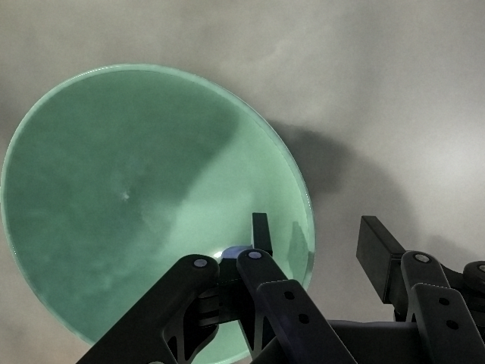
How far does the hand have to reach forward to get level with pixel (x=64, y=126)?
Answer:
2.3cm
How far does pixel (x=414, y=91) sit from the gripper fingertips?
A) 36.0cm B) 9.8cm C) 69.0cm D) 18.8cm
Answer:
B
Robot: what's my move to pixel (x=7, y=133) in my own frame, on all axes?
A) left: 19.7cm, up: 3.1cm and forward: 8.6cm B) left: 19.7cm, down: 3.1cm and forward: 8.6cm C) right: 19.7cm, down: 3.1cm and forward: 8.6cm D) right: 19.7cm, up: 3.1cm and forward: 8.6cm
Answer:
A
With depth held fixed, what translation aligns the gripper with pixel (x=64, y=126)?
A) left: 12.4cm and down: 4.6cm B) right: 12.4cm and up: 4.6cm C) left: 12.4cm and up: 4.6cm D) right: 12.4cm and down: 4.6cm
Answer:
C
